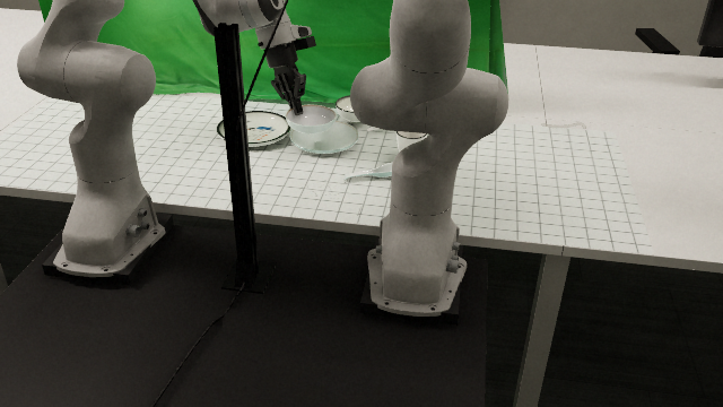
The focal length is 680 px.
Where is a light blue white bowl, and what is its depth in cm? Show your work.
Location: (321, 123)
Endpoints: (286, 119), (335, 119)
Span in pixels = 335 − 286 = 49 px
Actual span ≈ 12.6 cm
Depth = focal length × actual span / span in pixels = 680 × 12.6 / 49 = 174.9 cm
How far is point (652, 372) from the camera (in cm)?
209.5
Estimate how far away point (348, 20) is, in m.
1.85
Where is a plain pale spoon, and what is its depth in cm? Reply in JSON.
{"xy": [382, 173], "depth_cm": 157.0}
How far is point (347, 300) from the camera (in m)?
1.23
